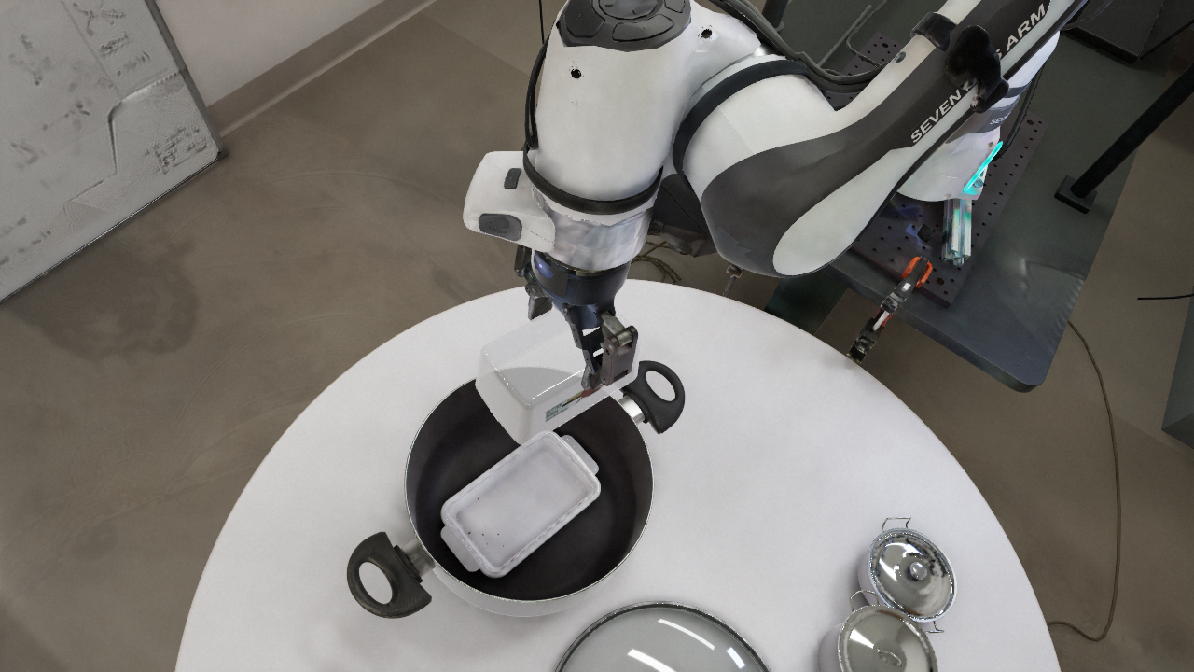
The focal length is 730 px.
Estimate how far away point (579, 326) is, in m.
0.59
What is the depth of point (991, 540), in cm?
86.1
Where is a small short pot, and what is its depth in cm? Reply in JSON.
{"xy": [868, 580], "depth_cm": 79.0}
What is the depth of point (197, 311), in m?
1.68
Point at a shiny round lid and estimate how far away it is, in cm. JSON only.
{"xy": [918, 586], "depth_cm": 77.1}
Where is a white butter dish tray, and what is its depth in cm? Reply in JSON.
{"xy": [512, 520], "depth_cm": 78.9}
